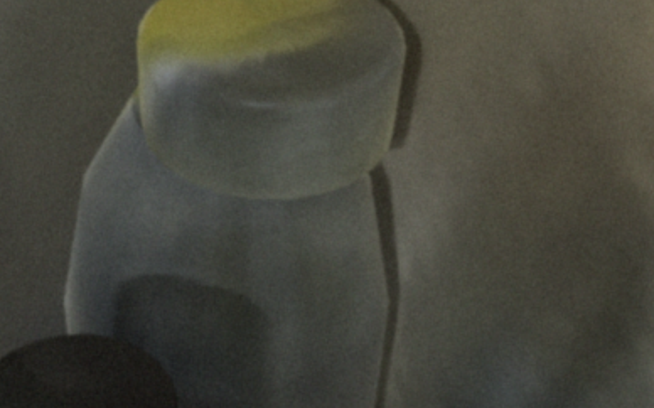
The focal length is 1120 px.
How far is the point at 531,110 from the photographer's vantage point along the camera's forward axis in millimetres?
149

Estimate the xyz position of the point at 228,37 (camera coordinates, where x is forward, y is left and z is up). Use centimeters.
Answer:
(13.9, 1.2, 2.0)

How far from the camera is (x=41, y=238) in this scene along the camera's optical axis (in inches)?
8.40

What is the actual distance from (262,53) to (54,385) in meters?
0.05

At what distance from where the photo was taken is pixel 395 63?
139 mm

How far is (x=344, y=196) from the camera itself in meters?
0.15

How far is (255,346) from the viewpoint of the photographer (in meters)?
0.15

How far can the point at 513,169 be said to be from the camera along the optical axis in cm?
15.5

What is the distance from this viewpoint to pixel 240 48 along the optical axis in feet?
0.45

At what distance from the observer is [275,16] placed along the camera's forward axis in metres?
0.14

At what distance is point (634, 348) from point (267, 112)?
59 mm

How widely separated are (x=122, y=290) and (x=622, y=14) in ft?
0.24

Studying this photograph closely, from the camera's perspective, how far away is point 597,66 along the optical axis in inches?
5.41

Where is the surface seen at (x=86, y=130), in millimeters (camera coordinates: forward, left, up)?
(208, 45, 14)

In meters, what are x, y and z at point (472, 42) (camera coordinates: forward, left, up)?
(0.153, -0.019, 0.021)

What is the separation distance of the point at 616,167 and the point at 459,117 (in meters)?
0.03

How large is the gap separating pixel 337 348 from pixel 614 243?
40 mm
